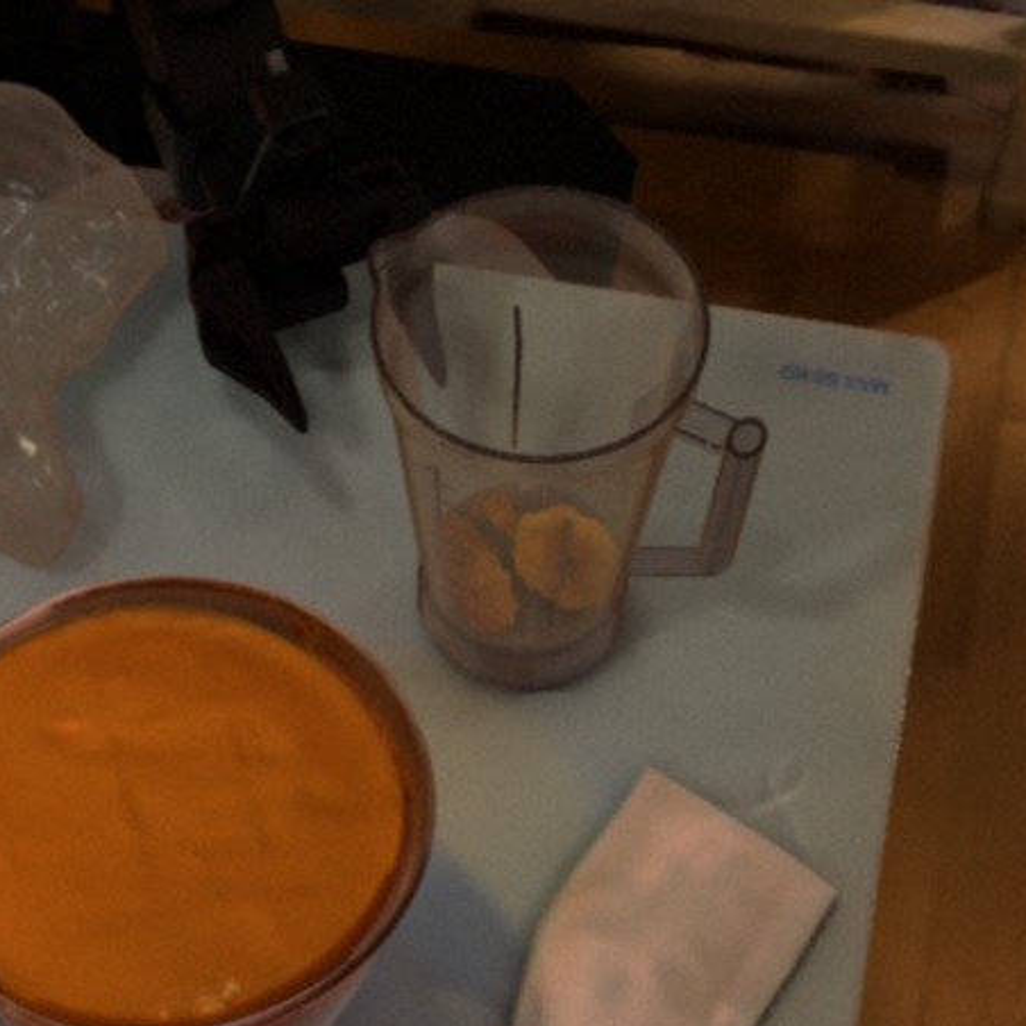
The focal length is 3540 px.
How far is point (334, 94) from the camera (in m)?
2.481
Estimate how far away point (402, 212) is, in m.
1.569
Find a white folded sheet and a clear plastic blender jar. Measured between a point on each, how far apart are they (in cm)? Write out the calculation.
White folded sheet: pixel (661, 1020), depth ≈ 145.9 cm
Clear plastic blender jar: pixel (543, 287), depth ≈ 146.4 cm
Difference in the image plane ≈ 30.6 cm
Depth difference = 146.4 − 145.9 = 0.5 cm
Straight-line distance = √(difference in the image plane² + depth difference²) = √(30.6² + 0.5²) = 30.6 cm
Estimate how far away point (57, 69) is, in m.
2.099
